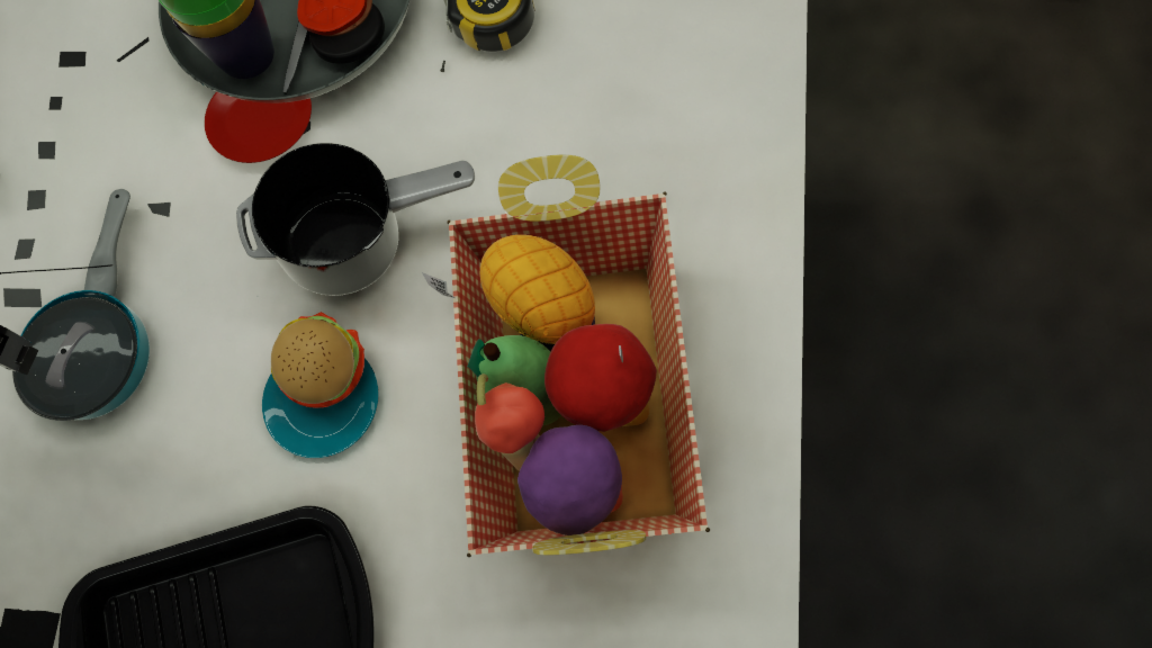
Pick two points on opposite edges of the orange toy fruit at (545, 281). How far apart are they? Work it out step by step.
True size: about 7.2 cm
Edge pixels: (494, 309), (578, 264)
Apparent size = sqrt((578 - 494)^2 + (309 - 264)^2) = 95 px
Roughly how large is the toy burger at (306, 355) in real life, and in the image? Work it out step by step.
True size: about 7.6 cm
Edge pixels: (275, 340), (358, 382)
Apparent size = sqrt((358 - 275)^2 + (382 - 340)^2) = 93 px
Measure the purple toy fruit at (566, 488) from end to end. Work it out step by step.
True size: about 7.9 cm
Edge pixels: (546, 527), (597, 430)
Apparent size = sqrt((597 - 546)^2 + (527 - 430)^2) = 110 px
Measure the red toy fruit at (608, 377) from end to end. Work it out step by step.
True size: about 8.1 cm
Edge pixels: (546, 362), (653, 388)
Apparent size = sqrt((653 - 546)^2 + (388 - 362)^2) = 110 px
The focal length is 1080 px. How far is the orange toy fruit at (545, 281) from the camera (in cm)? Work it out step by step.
Depth = focal length * true size / apparent size = 1080 * 7.2 / 95 = 81.9 cm
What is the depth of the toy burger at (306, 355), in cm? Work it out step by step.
Depth = focal length * true size / apparent size = 1080 * 7.6 / 93 = 88.3 cm
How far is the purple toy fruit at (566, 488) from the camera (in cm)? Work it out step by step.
Depth = focal length * true size / apparent size = 1080 * 7.9 / 110 = 77.6 cm
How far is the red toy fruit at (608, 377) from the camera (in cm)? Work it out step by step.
Depth = focal length * true size / apparent size = 1080 * 8.1 / 110 = 79.5 cm
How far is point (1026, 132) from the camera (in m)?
1.719
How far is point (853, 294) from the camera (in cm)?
167.2
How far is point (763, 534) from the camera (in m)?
0.857
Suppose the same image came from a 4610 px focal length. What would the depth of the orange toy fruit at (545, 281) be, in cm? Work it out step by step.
Depth = focal length * true size / apparent size = 4610 * 7.2 / 95 = 349.4 cm
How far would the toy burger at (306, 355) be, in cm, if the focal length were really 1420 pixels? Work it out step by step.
Depth = focal length * true size / apparent size = 1420 * 7.6 / 93 = 116.0 cm
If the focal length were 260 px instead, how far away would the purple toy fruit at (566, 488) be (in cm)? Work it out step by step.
Depth = focal length * true size / apparent size = 260 * 7.9 / 110 = 18.7 cm
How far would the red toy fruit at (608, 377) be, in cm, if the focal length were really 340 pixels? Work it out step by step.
Depth = focal length * true size / apparent size = 340 * 8.1 / 110 = 25.0 cm
